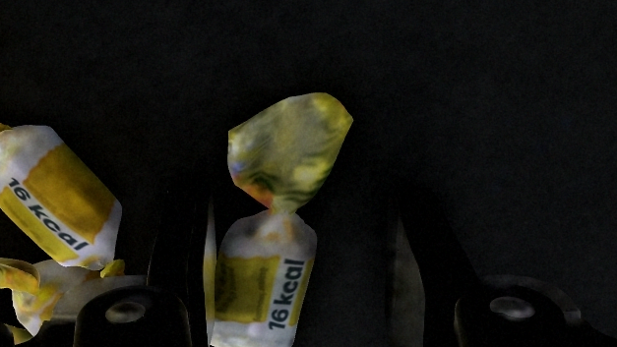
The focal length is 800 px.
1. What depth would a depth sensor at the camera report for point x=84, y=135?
5.3 inches
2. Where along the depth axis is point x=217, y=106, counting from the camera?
5.3 inches
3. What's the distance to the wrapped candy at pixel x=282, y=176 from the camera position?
5.2 inches
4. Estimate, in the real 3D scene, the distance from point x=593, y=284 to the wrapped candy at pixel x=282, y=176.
2.4 inches
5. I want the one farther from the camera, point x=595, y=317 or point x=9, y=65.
point x=595, y=317
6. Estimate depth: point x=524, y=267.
5.8 inches
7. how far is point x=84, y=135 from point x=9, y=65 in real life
0.6 inches
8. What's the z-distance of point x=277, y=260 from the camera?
5.2 inches
